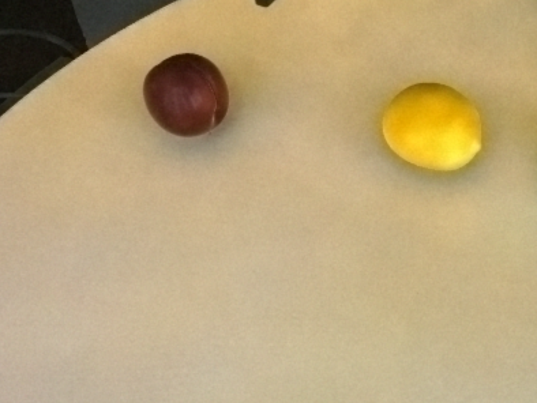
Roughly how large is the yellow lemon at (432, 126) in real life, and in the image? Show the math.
Actual span ≈ 5.9 cm
Endpoints: (382, 126), (480, 126)
Span in pixels = 480 - 382 = 98 px
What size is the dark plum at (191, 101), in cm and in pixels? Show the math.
Actual span ≈ 5.3 cm
Endpoints: (163, 60), (211, 131)
Span in pixels = √((211 - 163)² + (131 - 60)²) = 86 px
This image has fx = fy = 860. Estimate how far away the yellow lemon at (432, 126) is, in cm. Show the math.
Depth = focal length × actual span / span in pixels = 860 × 5.9 / 98 = 51.8 cm
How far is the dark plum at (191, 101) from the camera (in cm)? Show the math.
Depth = focal length × actual span / span in pixels = 860 × 5.3 / 86 = 53.0 cm
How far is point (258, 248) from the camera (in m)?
0.509
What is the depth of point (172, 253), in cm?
50.9
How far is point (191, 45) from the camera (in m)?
0.647
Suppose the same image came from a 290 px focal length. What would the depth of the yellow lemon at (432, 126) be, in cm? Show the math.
Depth = focal length × actual span / span in pixels = 290 × 5.9 / 98 = 17.5 cm
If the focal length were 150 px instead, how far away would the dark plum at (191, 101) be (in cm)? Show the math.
Depth = focal length × actual span / span in pixels = 150 × 5.3 / 86 = 9.2 cm
